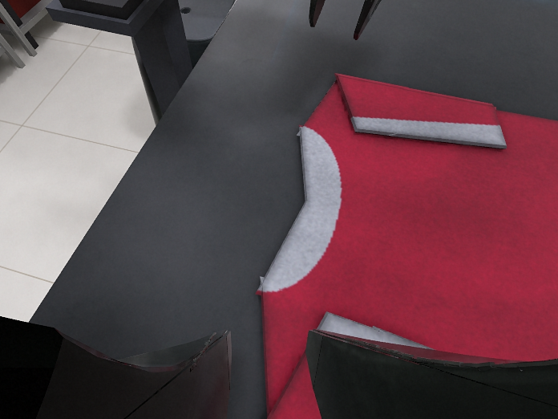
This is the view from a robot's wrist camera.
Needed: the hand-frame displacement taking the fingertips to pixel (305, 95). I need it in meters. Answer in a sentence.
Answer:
Travel 0.044 m to the right, 0.079 m up and 0.200 m forward.
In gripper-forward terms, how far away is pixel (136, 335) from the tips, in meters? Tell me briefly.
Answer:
Something like 0.047 m.
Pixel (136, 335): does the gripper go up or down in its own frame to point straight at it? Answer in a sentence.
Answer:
In gripper coordinates, pointing straight at pixel (136, 335) requires the gripper to move down.
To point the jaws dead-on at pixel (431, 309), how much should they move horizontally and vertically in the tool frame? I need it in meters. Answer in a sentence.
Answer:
In the gripper's own frame, pointing the fingers straight at pixel (431, 309) calls for a shift of 0.103 m to the right and 0.040 m down.
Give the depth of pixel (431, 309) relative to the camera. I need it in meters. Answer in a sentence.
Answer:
That's 0.160 m.
